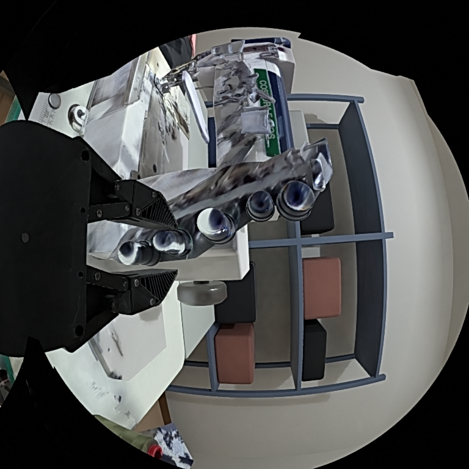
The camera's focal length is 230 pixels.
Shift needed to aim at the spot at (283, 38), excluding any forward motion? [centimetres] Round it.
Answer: right 13, up 33
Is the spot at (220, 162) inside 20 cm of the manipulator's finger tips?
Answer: yes
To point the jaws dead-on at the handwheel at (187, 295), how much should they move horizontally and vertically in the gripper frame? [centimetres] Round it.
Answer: left 4, down 7
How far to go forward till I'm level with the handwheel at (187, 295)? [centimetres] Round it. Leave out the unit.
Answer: 15
